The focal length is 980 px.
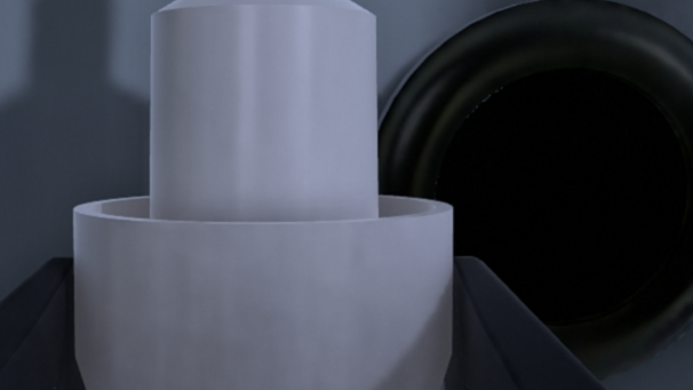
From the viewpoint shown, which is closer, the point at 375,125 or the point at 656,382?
the point at 375,125

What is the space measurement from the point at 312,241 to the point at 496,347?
1.9 cm

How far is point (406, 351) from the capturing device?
0.097m

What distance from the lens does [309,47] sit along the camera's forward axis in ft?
0.322

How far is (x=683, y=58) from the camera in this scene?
0.516 ft

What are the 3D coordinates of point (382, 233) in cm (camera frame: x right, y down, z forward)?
(0.3, 0.4, 9.4)

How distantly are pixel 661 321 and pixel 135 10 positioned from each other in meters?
0.098

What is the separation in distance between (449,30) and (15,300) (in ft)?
0.290

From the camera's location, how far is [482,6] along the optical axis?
6.25 inches

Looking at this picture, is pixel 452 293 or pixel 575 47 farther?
pixel 575 47

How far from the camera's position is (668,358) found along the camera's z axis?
17.1 cm

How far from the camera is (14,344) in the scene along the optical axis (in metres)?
0.086

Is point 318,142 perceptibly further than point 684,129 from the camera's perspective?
No

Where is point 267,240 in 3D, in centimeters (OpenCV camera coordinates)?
(-0.7, 0.4, 9.0)

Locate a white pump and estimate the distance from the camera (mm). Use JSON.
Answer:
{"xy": [231, 257], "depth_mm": 90}

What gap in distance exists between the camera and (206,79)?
98mm

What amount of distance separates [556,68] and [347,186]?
0.066 meters

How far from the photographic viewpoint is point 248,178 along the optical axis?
0.098 meters
